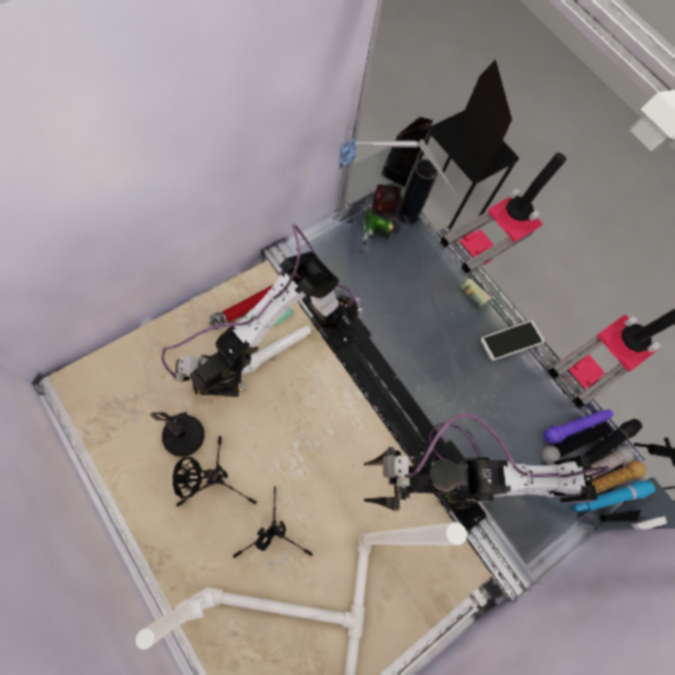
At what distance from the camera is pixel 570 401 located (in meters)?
1.525

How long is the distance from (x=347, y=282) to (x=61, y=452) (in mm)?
913

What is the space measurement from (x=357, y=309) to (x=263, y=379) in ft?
1.225

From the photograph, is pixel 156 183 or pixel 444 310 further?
pixel 444 310

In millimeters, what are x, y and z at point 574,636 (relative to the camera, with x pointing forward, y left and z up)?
(972, -451, -570)

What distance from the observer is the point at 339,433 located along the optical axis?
142.2 centimetres

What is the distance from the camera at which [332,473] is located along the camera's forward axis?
138.0cm

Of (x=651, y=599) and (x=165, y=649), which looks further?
(x=165, y=649)

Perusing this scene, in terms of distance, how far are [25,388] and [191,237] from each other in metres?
0.576

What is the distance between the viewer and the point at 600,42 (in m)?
0.681

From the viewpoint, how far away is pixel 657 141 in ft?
2.011

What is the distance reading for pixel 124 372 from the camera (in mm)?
1419

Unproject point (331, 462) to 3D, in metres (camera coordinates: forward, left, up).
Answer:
(1.391, 0.016, -0.340)

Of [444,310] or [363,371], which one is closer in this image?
[363,371]

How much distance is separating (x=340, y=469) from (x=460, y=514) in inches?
13.45

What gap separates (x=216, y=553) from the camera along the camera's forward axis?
1278mm

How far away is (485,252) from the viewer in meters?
1.658
